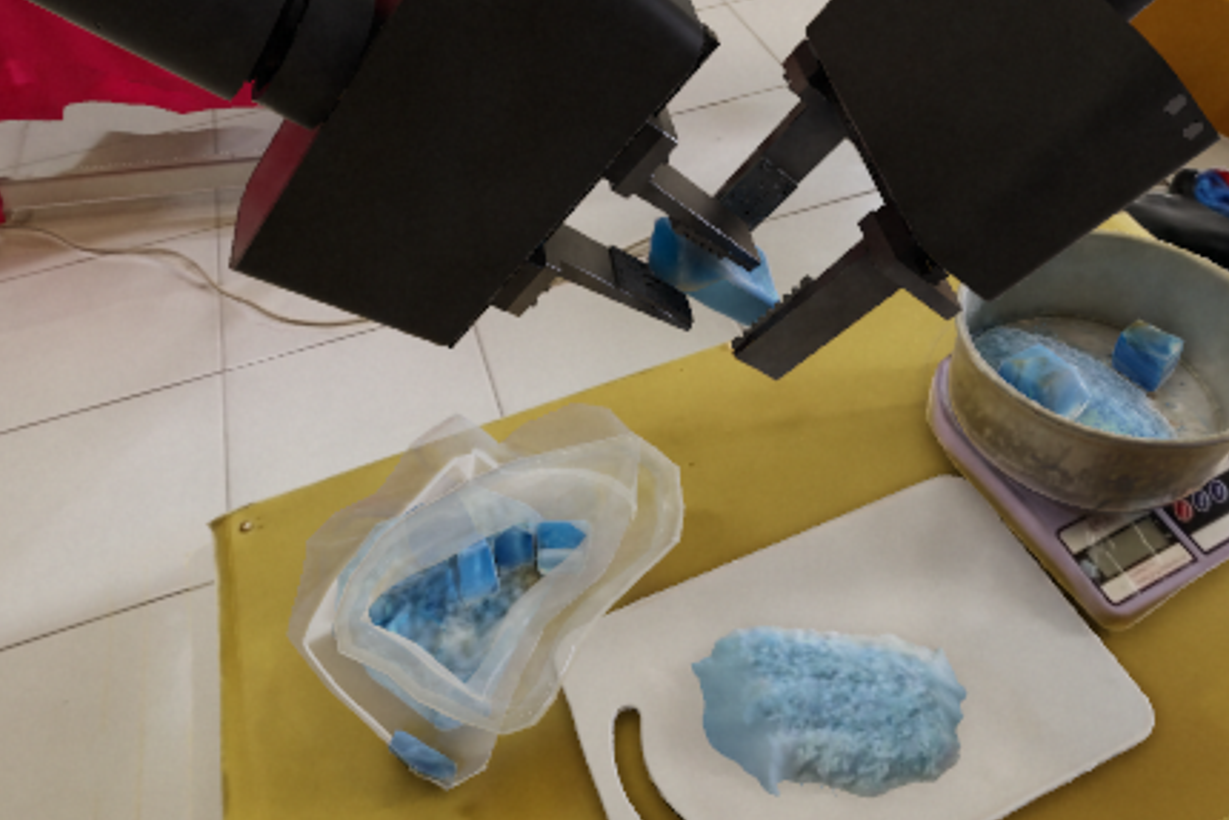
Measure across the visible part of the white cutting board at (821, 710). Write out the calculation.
True size ≈ 30.1 cm
Opposite edges: (608, 817), (1060, 592)
Size in pixels = sqrt((1060 - 608)^2 + (817 - 592)^2) = 505 px
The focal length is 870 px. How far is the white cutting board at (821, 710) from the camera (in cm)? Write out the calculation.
Distance = focal length * true size / size in pixels = 870 * 30.1 / 505 = 51.9 cm
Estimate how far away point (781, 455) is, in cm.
62.6
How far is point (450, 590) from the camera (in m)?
0.557
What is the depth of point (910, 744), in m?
0.473
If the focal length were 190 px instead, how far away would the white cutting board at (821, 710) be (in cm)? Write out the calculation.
Distance = focal length * true size / size in pixels = 190 * 30.1 / 505 = 11.3 cm
